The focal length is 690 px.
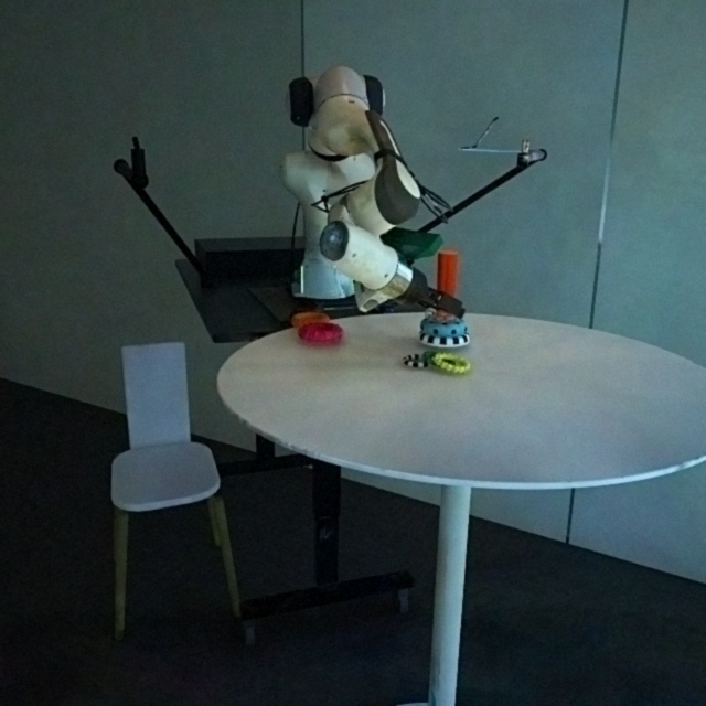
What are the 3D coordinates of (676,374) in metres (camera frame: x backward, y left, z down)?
(-1.272, -0.596, 0.040)

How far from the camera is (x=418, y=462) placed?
0.907 m

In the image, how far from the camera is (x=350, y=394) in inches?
45.42

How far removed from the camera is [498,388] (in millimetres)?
1187

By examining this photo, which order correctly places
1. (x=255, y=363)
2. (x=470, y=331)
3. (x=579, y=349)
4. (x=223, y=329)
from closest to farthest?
1. (x=255, y=363)
2. (x=579, y=349)
3. (x=470, y=331)
4. (x=223, y=329)

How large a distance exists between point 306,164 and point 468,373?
32.10 inches

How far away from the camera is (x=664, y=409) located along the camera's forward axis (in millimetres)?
1099

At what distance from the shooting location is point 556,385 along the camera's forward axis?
3.959ft

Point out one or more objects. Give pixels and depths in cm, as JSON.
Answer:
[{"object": "pink ring", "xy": [329, 335], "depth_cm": 143.5}, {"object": "white chair", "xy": [161, 459], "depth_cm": 231.2}, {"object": "orange upright post", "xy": [445, 261], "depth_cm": 138.8}]

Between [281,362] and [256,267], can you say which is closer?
[281,362]

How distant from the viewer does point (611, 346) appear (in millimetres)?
1445

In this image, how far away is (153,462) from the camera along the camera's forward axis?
2.288 m

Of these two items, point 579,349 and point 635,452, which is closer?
point 635,452

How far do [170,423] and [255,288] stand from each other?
0.611 m

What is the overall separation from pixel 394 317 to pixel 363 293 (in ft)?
1.200

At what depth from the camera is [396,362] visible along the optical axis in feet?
4.353

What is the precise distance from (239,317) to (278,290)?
1.024ft

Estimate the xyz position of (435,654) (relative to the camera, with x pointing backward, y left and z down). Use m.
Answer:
(-1.453, -0.173, 0.634)
